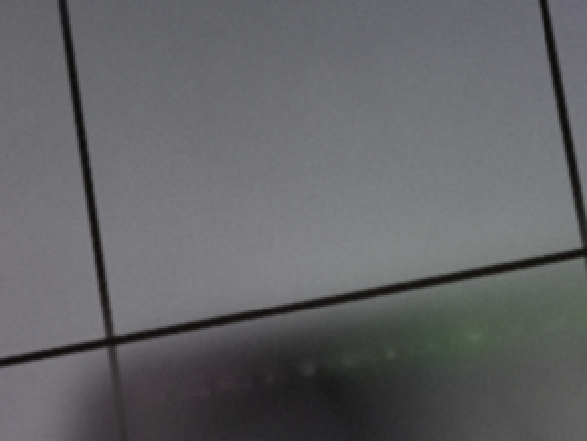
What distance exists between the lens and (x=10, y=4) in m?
0.979

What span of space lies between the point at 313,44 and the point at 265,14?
1.30 inches

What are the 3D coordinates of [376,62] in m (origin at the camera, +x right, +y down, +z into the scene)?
(0.047, -0.089, 0.930)

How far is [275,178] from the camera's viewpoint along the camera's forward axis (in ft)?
3.062

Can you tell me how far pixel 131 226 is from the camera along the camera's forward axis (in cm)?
94.7

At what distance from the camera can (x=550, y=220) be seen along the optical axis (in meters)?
0.898

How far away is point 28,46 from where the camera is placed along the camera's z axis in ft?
3.195

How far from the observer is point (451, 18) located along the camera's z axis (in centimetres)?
92.4

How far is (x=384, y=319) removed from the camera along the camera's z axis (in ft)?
2.986

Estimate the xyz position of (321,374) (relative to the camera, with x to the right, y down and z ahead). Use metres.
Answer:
(0.015, 0.085, 0.914)

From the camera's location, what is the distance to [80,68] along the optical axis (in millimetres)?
966

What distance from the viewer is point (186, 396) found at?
36.52 inches

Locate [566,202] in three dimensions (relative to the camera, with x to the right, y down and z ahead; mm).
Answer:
(149, -10, 898)
